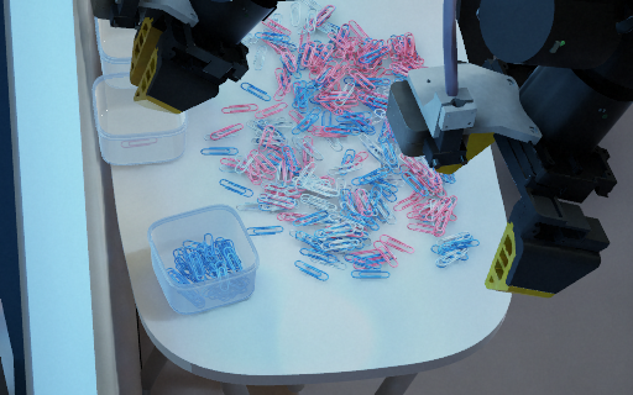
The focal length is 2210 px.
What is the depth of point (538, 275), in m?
1.303
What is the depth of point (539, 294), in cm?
131.9
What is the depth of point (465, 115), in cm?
124.8
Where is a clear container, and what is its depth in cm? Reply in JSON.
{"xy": [189, 227], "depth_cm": 175.5}
